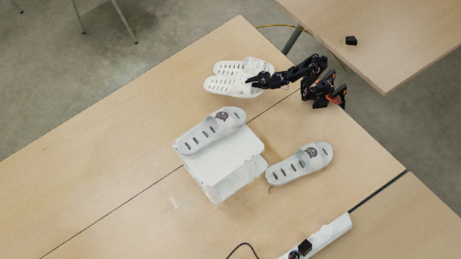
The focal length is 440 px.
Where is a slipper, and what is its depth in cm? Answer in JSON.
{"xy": [308, 154], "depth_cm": 159.1}
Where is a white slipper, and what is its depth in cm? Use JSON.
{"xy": [236, 86], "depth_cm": 171.7}
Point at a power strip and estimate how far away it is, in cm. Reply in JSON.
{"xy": [336, 226], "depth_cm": 146.3}
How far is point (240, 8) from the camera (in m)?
3.119
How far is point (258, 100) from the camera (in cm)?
181.9
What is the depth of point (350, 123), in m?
1.690
